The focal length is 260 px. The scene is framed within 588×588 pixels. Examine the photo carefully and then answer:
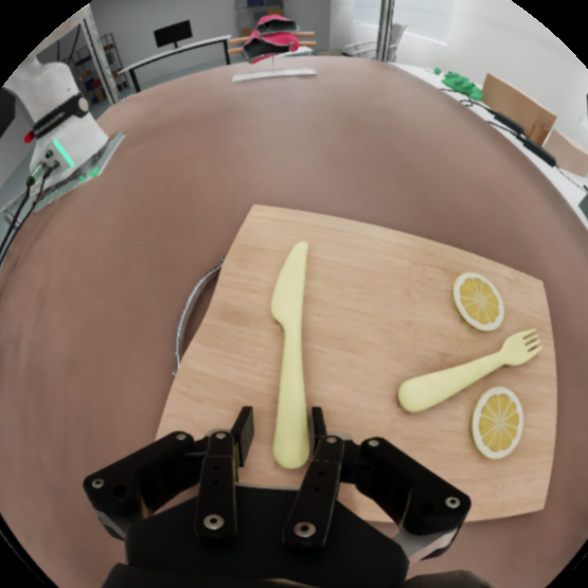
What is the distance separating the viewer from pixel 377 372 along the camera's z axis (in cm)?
16.5

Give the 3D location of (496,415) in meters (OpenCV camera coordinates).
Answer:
(0.152, 0.089, 0.136)

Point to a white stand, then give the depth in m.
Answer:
(242, 76), 0.586 m

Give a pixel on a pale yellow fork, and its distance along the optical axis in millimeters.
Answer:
(419, 398), 146 millimeters

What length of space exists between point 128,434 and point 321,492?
0.594ft

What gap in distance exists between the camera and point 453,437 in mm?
137

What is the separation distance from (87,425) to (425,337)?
0.300 m

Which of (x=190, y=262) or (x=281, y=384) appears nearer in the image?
(x=281, y=384)

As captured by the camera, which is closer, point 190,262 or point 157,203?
point 190,262

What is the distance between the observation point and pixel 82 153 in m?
0.342

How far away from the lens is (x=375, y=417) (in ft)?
0.491

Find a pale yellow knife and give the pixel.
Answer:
[286, 310]

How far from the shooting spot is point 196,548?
41 mm

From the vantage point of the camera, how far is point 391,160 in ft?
1.028

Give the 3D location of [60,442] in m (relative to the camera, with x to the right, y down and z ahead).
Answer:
(-0.230, 0.137, 0.147)

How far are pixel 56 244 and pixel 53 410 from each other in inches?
10.18

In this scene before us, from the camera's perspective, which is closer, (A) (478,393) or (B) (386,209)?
(A) (478,393)

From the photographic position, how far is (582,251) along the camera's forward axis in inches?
9.44

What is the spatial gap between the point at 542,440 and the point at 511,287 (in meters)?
0.150

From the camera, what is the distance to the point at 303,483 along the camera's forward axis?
6.9cm
